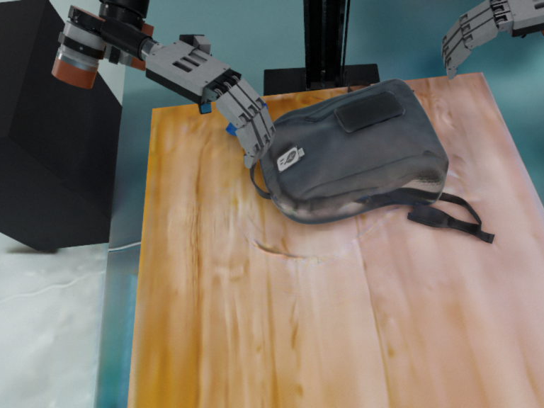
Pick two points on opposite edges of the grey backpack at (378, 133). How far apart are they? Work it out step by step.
Actual span ≈ 33.6 cm
Opposite edges: (371, 210), (384, 80)
Apparent span = √((384 − 371)² + (210 − 80)²) = 131 px
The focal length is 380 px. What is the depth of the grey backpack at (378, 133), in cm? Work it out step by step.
Depth = focal length × actual span ÷ apparent span = 380 × 33.6 ÷ 131 = 97.5 cm
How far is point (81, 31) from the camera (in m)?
0.669
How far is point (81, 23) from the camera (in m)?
0.674
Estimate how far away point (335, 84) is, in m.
1.566
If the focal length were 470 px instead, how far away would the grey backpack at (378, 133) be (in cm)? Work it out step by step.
Depth = focal length × actual span ÷ apparent span = 470 × 33.6 ÷ 131 = 120.5 cm
